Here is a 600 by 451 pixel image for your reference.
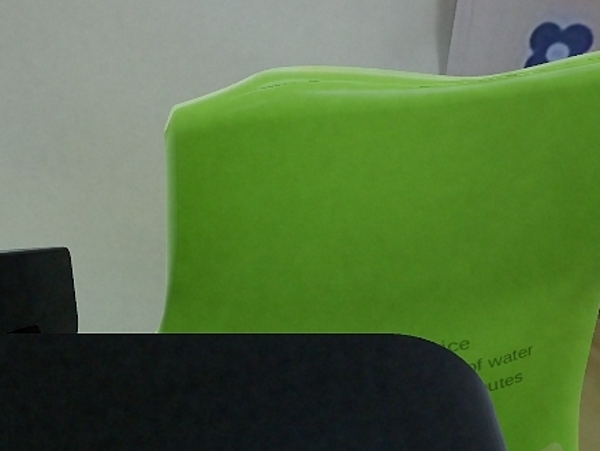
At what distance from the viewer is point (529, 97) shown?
9.9cm

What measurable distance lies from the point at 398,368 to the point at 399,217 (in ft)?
0.230

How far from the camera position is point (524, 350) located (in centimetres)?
13.1

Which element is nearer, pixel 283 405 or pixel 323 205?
pixel 283 405

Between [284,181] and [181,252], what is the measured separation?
2.0 cm

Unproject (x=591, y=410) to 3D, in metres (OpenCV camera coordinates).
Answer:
(0.131, 0.083, 0.362)

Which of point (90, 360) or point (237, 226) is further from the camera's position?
point (237, 226)

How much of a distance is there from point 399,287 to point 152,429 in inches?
3.18

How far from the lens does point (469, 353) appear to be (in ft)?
0.415

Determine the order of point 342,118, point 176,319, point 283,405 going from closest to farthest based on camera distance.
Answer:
point 283,405
point 342,118
point 176,319

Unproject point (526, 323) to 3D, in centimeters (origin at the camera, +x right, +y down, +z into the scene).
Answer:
(3.6, 1.5, 12.7)

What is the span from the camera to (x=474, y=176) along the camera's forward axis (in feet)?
0.346

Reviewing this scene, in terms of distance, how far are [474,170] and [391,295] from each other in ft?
0.074

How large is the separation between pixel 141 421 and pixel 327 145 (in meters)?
0.068

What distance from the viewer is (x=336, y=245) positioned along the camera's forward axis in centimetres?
11.0

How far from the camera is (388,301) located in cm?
11.6

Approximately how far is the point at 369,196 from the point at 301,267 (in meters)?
0.014

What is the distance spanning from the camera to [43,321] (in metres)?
0.112

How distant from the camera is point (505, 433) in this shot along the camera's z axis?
5.59 inches

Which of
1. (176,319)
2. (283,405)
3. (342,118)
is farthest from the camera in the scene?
(176,319)

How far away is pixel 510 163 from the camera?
10.5 centimetres

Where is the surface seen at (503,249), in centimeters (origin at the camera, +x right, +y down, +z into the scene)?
(2.9, 0.3, 11.4)

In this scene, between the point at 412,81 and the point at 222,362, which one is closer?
the point at 222,362
